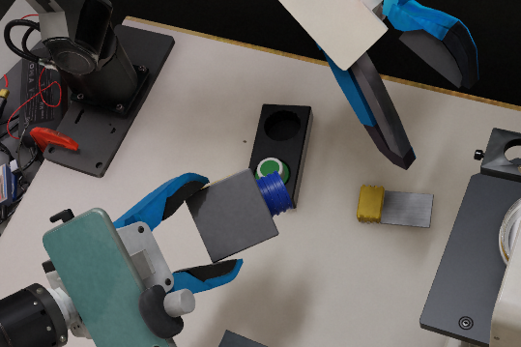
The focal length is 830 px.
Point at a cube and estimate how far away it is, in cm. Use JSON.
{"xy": [241, 225], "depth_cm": 79.5}
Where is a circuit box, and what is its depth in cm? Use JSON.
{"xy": [0, 196], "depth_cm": 120.1}
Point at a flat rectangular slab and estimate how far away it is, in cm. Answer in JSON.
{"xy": [414, 210], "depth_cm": 97.9}
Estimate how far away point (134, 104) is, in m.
1.16
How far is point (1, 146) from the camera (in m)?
1.27
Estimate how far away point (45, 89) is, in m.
1.26
